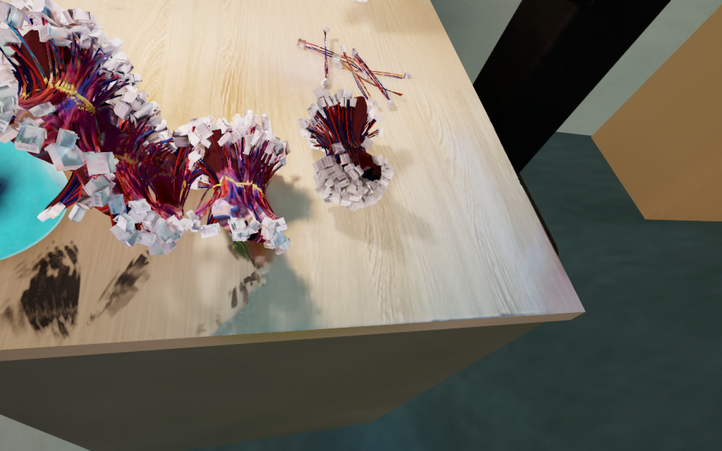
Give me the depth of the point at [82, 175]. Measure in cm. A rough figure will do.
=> 25
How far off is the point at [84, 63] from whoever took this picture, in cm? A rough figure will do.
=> 27
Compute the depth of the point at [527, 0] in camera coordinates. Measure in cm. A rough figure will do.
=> 77
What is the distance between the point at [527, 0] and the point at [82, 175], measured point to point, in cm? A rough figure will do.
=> 83
